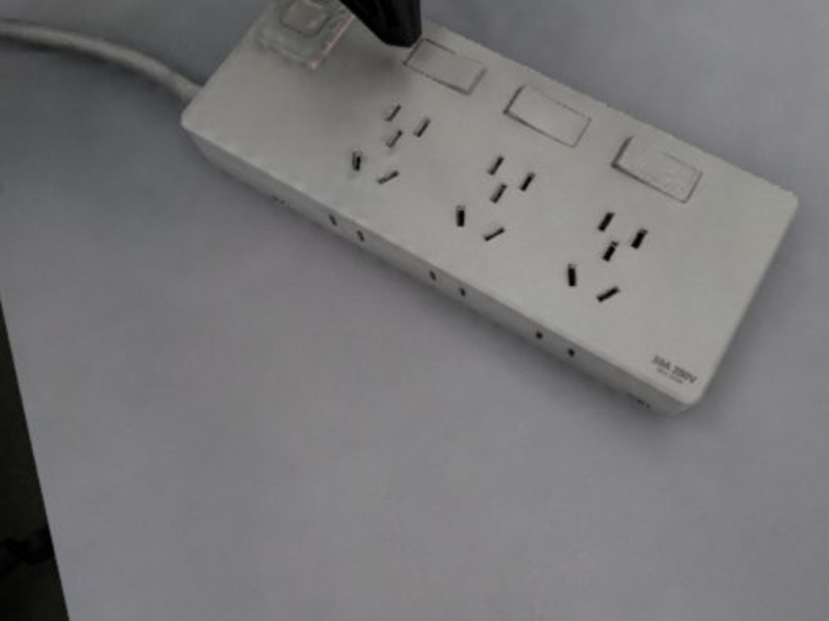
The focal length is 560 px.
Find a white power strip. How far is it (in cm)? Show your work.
Position in the image: (540, 192)
Edge pixels: (229, 55), (745, 313)
Size in the image = √((745 - 229)² + (313 - 55)²) = 577 px
True size ≈ 21.2 cm
Depth = focal length × true size / size in the image = 560 × 21.2 / 577 = 20.6 cm
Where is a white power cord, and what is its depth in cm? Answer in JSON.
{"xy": [175, 80], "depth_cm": 22.4}
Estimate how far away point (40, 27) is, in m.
0.238
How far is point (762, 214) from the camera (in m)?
0.193
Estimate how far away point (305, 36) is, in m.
0.214
